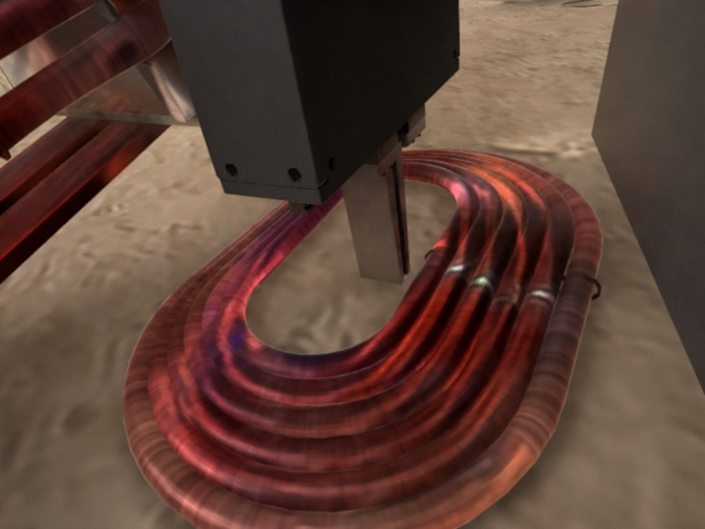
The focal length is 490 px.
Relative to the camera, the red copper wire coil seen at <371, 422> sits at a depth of 7.6 inches.
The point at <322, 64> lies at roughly 5.9 inches from the camera.
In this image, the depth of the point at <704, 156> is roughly 6.0 inches.
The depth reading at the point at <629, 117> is 8.9 inches.
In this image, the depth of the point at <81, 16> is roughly 12.1 inches.
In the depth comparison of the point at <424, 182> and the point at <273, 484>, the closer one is the point at <273, 484>.
